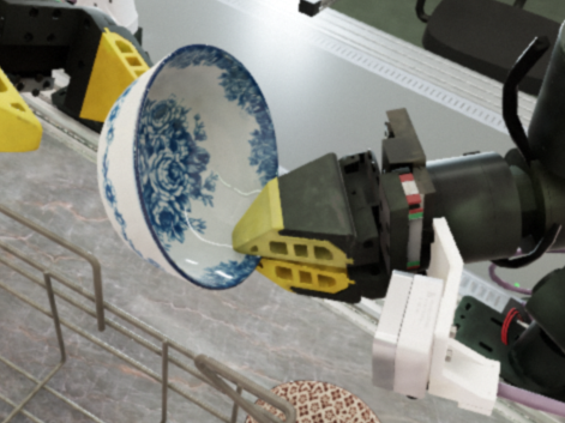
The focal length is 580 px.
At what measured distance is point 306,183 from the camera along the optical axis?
0.300 meters

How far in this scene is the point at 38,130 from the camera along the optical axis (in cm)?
26.7

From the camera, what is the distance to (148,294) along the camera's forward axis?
2.030 ft

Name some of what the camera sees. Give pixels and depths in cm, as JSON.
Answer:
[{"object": "grey wire dish rack", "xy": [203, 370], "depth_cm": 32.0}]

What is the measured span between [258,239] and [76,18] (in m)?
0.181

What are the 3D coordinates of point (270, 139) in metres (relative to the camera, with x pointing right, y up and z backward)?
(-0.007, 0.040, -0.323)

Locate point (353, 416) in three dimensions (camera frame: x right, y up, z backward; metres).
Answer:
(0.060, -0.174, -0.493)

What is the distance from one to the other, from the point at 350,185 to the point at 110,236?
426 mm

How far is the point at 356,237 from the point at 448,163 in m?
0.067

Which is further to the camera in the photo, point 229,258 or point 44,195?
point 44,195

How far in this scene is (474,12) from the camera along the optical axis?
1951 mm

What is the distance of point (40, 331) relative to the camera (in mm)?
569

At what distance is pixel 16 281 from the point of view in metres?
0.605

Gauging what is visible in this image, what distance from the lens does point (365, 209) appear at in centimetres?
28.9

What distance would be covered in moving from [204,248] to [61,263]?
0.380m

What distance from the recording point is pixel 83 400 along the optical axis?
0.528m

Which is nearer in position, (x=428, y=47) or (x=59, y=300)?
(x=59, y=300)

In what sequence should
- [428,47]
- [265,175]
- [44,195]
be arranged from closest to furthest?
[265,175] → [44,195] → [428,47]
